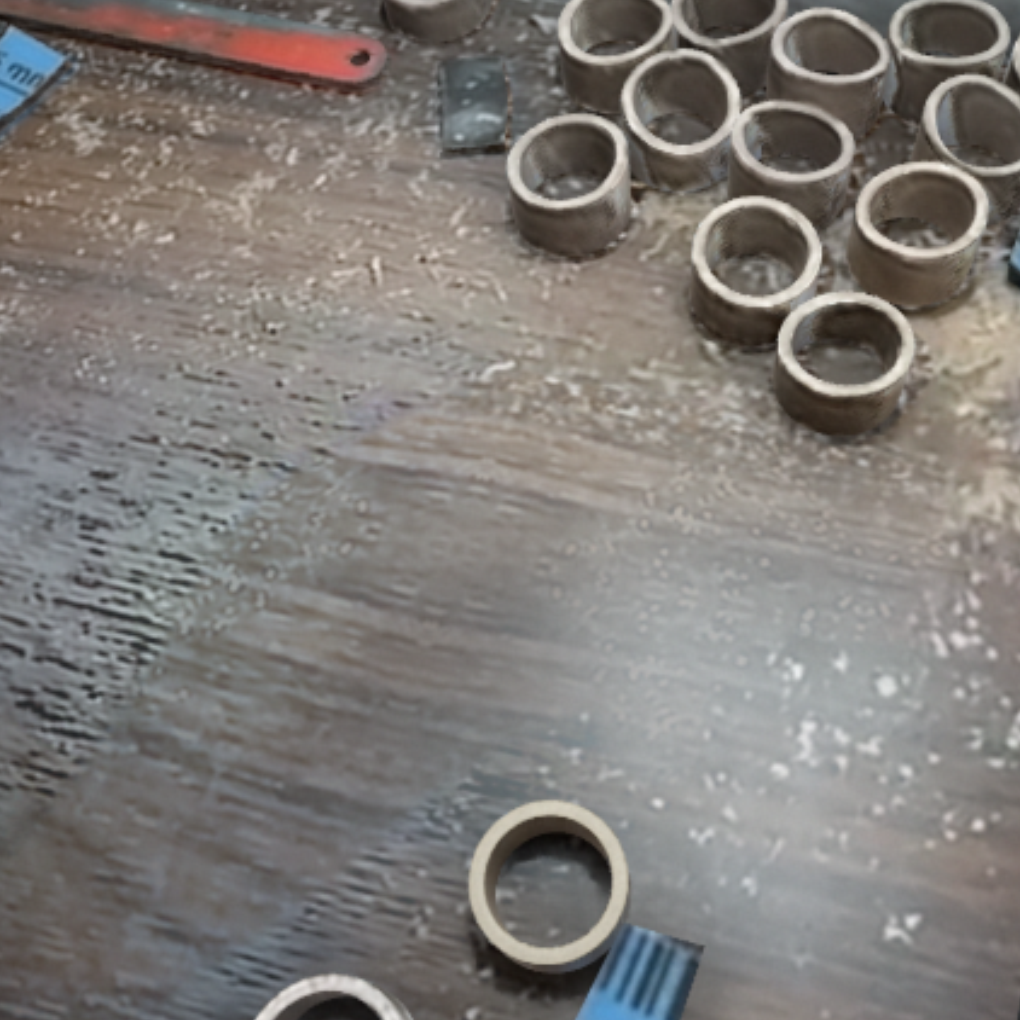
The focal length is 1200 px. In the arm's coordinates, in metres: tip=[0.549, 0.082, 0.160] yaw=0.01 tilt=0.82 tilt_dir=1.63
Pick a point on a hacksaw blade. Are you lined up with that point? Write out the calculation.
Hacksaw blade: at (131, 13)
Where the gripper would land if lowered straight down: (560, 994)
Error right in the picture ≈ -0.085 m
Error up in the picture ≈ 0.179 m
Picture right, in the arm's axes = (cos(yaw), sin(yaw)) = (cos(0.01), sin(0.01)) = (1.000, 0.010)
Picture up, in the arm's axes = (-sin(yaw), cos(yaw)) = (-0.010, 1.000)
Move = error right × picture right + error up × picture up = -0.085 × (1.000, 0.010) + 0.179 × (-0.010, 1.000) = (-0.087, 0.178) m
Target = tip + move = (0.549, 0.082) + (-0.087, 0.178) = (0.462, 0.260) m
Length of the move = √((-0.087)² + 0.178²) = 0.198 m
Lined up (within 0.02 m)? 0.198 ≥ 0.02, so no
